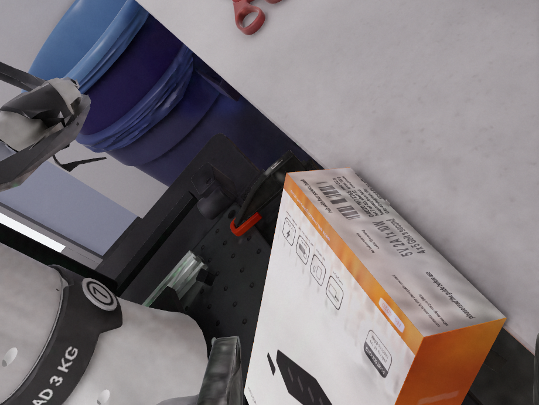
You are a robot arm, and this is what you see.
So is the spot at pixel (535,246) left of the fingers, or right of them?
right
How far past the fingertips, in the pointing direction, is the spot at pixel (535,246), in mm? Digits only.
69
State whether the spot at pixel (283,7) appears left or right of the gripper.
left
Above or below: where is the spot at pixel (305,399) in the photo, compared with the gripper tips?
below
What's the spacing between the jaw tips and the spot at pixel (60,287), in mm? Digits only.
290
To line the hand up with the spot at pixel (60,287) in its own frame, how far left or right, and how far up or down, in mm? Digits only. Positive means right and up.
-187, -57
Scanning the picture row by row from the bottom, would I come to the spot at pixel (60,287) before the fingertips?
no
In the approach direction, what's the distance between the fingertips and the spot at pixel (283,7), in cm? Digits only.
36.2
